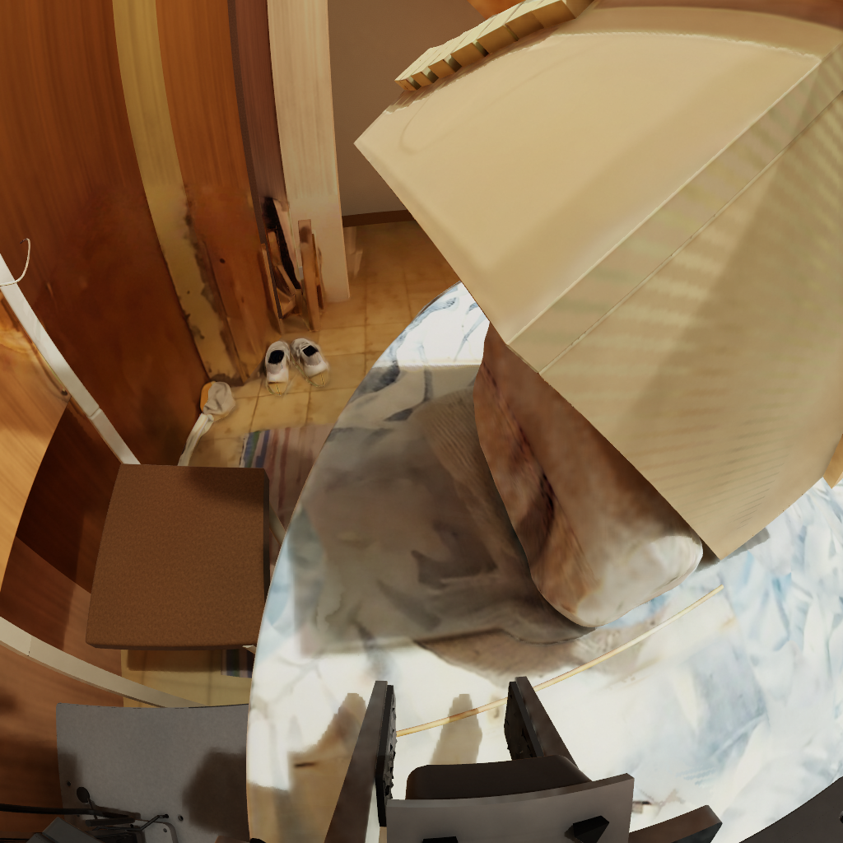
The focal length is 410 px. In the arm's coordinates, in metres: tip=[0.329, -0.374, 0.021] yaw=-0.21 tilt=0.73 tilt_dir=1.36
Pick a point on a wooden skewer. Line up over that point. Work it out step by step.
Wooden skewer: at (653, 630)
Where the gripper would land: (445, 715)
Error right in the picture ≈ 0.102 m
Error up in the picture ≈ 0.028 m
Picture right, in the arm's axes = (cos(yaw), sin(yaw)) = (cos(-0.21), sin(-0.21)) = (0.978, -0.208)
Picture up, in the arm's axes = (-sin(yaw), cos(yaw)) = (0.208, 0.978)
Move = error right · picture right + error up · picture up = 0.102 · (0.978, -0.208) + 0.028 · (0.208, 0.978) = (0.106, 0.006) m
Goal = tip + move = (0.329, -0.374) + (0.106, 0.006) = (0.435, -0.368) m
Length of the move = √(0.106² + 0.006²) = 0.106 m
Lined up before moving (within 0.02 m)? 0.106 ≥ 0.02, so no
